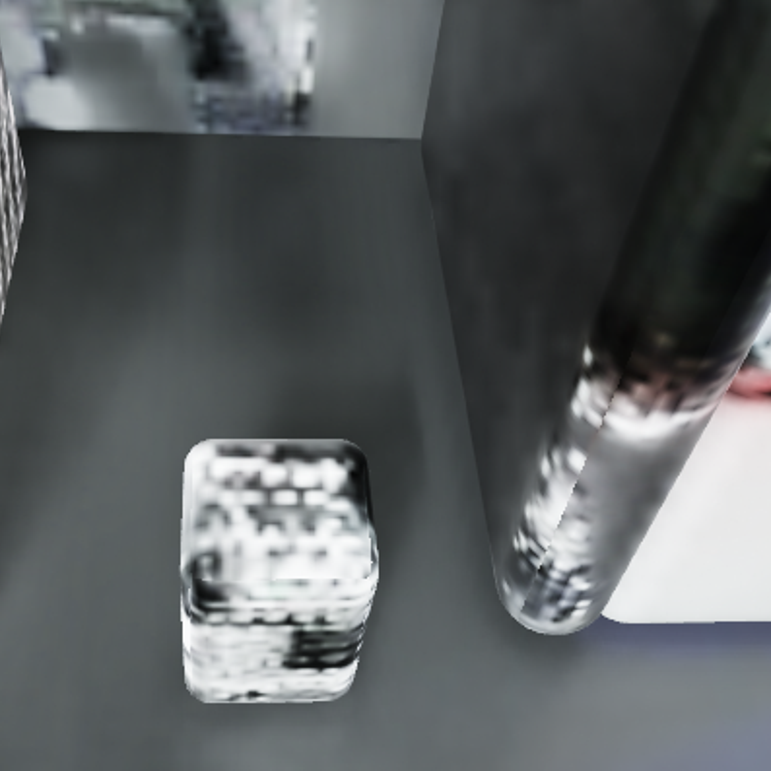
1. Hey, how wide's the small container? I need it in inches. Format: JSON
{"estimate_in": 1.4}
